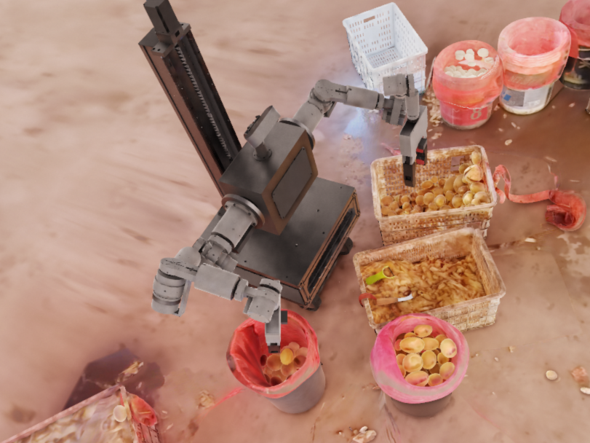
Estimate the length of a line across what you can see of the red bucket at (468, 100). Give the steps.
Real span ≈ 44.1 cm
Edge pixels: (467, 40), (467, 129)
Apparent span = 129 − 40 = 89 px
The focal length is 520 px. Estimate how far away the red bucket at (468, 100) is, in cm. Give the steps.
Depth = focal length × real span ÷ apparent span = 520 × 44.1 ÷ 89 = 257.7 cm
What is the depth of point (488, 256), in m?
2.082
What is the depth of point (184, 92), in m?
1.641
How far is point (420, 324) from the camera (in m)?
1.923
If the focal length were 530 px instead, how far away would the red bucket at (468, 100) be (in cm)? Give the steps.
Depth = focal length × real span ÷ apparent span = 530 × 44.1 ÷ 89 = 262.6 cm
